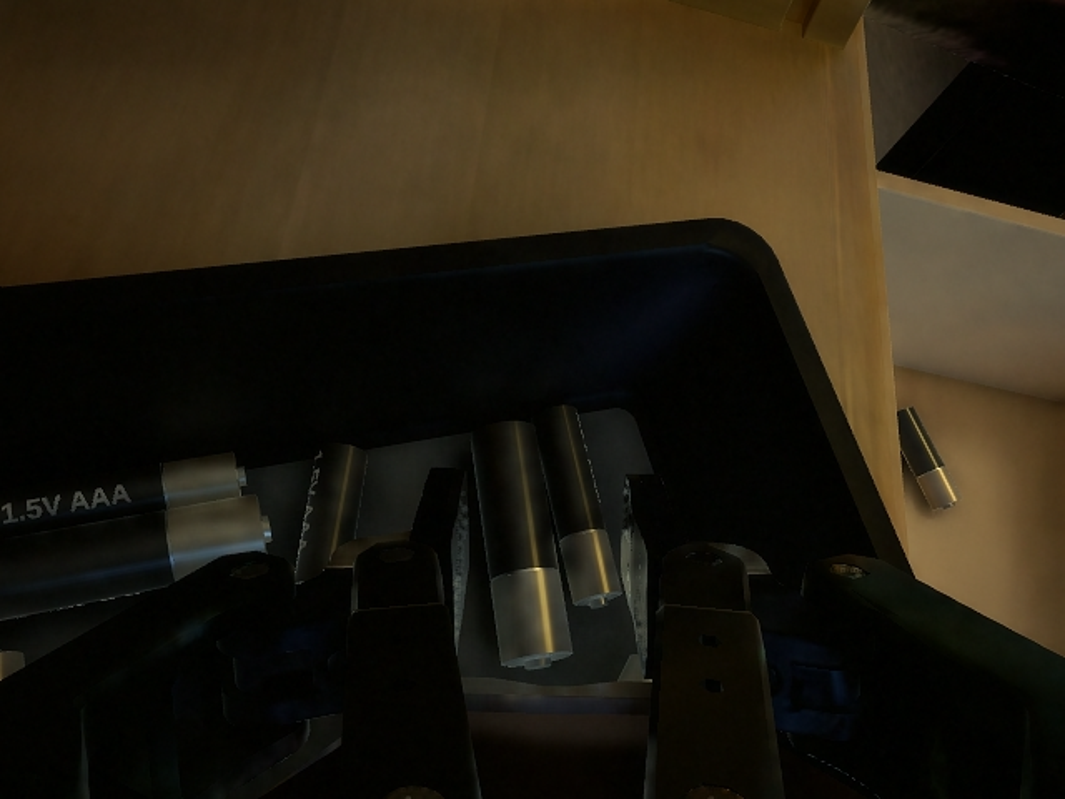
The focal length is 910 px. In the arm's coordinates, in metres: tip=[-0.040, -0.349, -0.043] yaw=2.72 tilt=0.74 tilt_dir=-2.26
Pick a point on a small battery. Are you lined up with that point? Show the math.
Small battery: pixel (559, 460)
Going straight down, the gripper lands at: (538, 526)
Error right in the picture ≈ 0.006 m
Error up in the picture ≈ 0.016 m
Picture right, in the arm's axes = (cos(yaw), sin(yaw)) = (cos(2.72), sin(2.72)) = (-0.912, 0.409)
Picture up, in the arm's axes = (-sin(yaw), cos(yaw)) = (-0.409, -0.912)
Move = error right × picture right + error up × picture up = 0.006 × (-0.912, 0.409) + 0.016 × (-0.409, -0.912) = (-0.012, -0.012) m
Target = tip + move = (-0.040, -0.349) + (-0.012, -0.012) = (-0.052, -0.361) m
Length of the move = √((-0.012)² + (-0.012)²) = 0.017 m
Lined up (within 0.02 m)? 0.017 < 0.02, so yes
